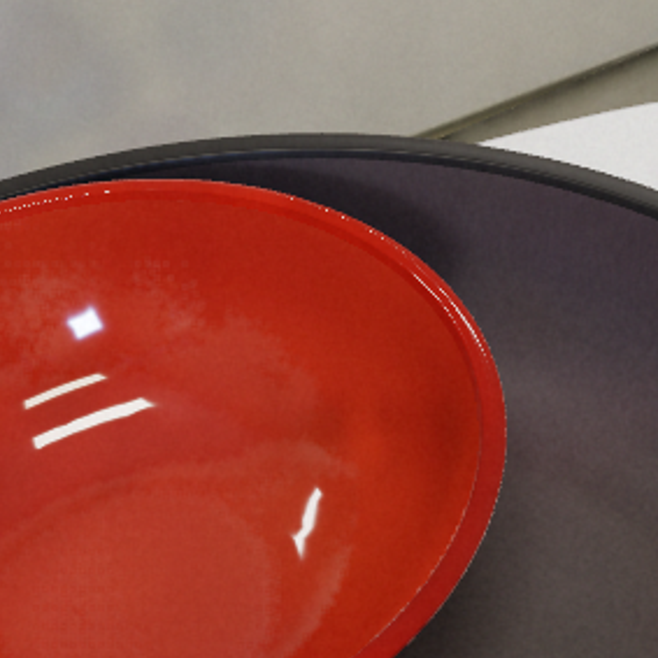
Point (445, 640) is how far from the red bowl near (61, 454) in meters? Leave out the unit.

0.103

Point (468, 417) is how far from point (280, 487) in meters? Leave out the unit.

0.064

Point (287, 503) is how far from point (596, 584) in meters? Leave out the unit.

0.073

Point (447, 575) is how far from point (33, 456) in meters? Leave out the unit.

0.132

